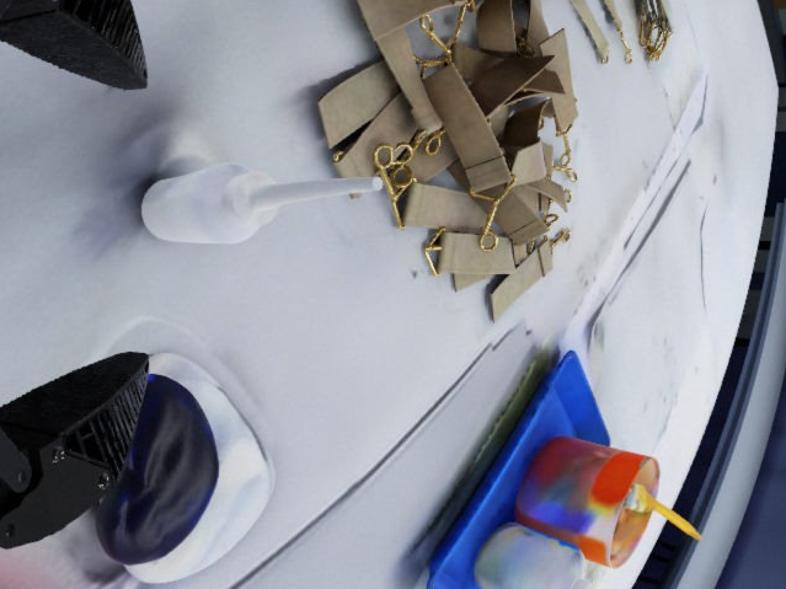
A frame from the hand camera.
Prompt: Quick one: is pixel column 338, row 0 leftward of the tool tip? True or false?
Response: false

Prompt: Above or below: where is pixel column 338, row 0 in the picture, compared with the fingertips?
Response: above

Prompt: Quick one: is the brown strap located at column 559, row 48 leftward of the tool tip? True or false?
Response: false

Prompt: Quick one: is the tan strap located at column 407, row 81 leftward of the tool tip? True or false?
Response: false

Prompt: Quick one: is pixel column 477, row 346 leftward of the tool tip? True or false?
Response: false

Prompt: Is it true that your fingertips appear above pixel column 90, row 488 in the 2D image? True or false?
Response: true

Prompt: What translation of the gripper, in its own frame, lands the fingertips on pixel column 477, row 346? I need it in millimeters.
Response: right 163 millimeters, down 117 millimeters and forward 293 millimeters

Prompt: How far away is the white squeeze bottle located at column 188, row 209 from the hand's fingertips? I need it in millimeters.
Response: 28 millimeters

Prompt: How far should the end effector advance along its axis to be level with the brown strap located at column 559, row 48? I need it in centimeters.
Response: 28.6 centimeters

